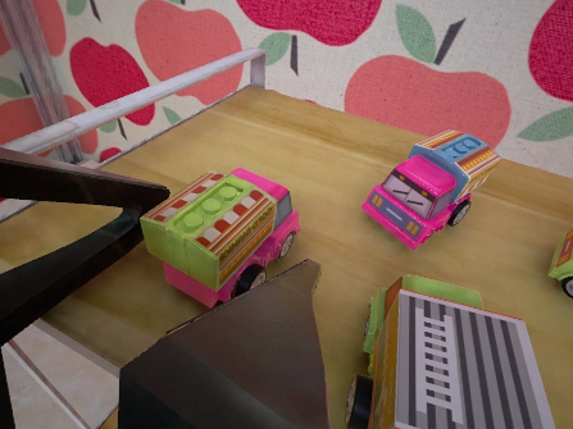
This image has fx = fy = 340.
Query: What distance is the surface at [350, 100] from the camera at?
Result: The camera is 432 millimetres from the surface at [350, 100].
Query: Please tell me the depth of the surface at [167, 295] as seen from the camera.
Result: 109 millimetres or so.
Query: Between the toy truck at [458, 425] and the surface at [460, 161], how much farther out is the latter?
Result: by 73 millimetres
